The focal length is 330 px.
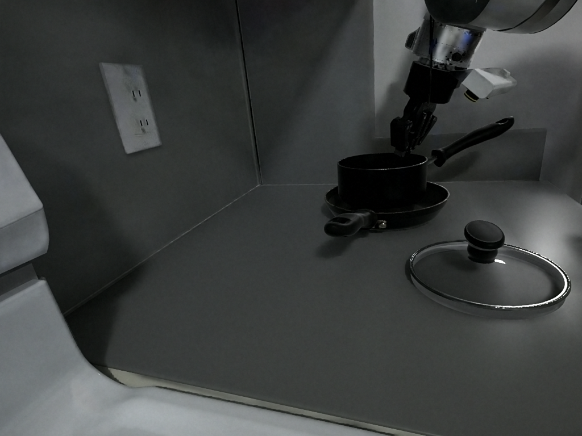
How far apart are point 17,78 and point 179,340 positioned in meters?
0.303

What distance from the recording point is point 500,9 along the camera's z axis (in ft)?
1.131

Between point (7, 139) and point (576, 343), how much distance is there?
53.5cm

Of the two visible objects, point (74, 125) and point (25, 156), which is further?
point (74, 125)

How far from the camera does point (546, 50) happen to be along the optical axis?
589 mm

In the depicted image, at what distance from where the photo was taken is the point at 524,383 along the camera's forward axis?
23.2cm

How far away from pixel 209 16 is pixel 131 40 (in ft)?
0.765

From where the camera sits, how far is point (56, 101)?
1.180 feet

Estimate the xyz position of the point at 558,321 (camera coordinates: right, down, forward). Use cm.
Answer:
(23.4, 9.0, 28.6)

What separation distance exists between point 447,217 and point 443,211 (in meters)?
0.027

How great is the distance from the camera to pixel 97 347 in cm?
31.7

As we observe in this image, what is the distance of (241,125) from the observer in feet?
2.483

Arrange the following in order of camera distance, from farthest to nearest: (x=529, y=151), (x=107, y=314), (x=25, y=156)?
(x=529, y=151), (x=107, y=314), (x=25, y=156)

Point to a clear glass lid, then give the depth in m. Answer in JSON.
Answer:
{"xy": [526, 286], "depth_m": 0.306}

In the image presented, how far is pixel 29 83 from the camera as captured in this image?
33.4 cm

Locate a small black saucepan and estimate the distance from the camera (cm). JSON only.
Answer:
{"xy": [398, 187], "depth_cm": 48.4}

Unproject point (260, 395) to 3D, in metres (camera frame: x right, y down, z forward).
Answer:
(-0.023, 0.133, 0.246)

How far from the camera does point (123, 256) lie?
0.449 m

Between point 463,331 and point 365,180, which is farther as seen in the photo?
point 365,180
